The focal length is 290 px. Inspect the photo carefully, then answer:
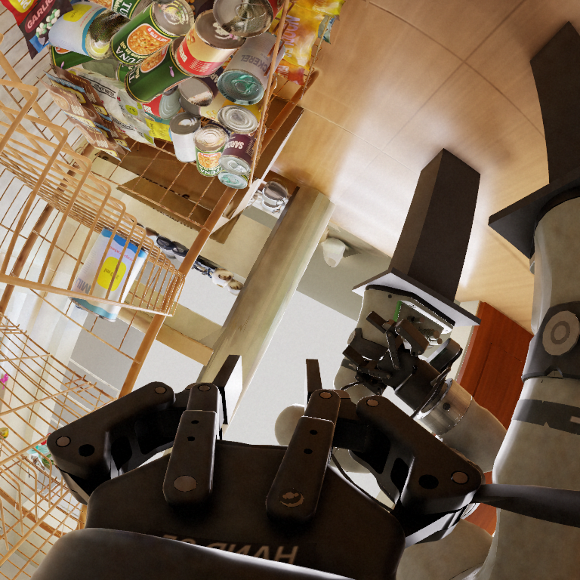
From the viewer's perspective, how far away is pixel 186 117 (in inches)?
16.23

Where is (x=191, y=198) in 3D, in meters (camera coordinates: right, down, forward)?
(-0.236, -0.218, 0.655)

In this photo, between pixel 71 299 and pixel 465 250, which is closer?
pixel 71 299

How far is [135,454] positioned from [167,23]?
33.5cm

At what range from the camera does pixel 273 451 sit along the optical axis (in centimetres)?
8.1

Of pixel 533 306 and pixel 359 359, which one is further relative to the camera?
pixel 359 359

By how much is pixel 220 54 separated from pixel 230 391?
27.9cm

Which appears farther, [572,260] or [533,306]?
[533,306]

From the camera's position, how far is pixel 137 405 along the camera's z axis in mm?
94

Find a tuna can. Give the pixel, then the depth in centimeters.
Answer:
(162,31), 18.1 centimeters

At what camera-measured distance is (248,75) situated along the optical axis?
24.3 cm

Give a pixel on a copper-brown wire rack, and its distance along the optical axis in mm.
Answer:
[225, 202], 503 mm

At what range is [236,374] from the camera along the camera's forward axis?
0.15 meters

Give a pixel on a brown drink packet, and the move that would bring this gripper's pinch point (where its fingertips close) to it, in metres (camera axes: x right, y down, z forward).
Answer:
(85,112), offset (-0.278, -0.296, 0.130)

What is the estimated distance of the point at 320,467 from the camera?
0.07 metres

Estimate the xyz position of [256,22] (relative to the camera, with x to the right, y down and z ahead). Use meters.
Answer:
(-0.029, -0.227, 0.175)

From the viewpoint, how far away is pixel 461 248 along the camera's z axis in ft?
1.95

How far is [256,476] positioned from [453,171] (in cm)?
78.7

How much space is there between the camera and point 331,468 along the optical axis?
0.07 metres

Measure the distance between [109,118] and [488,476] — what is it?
2.06m
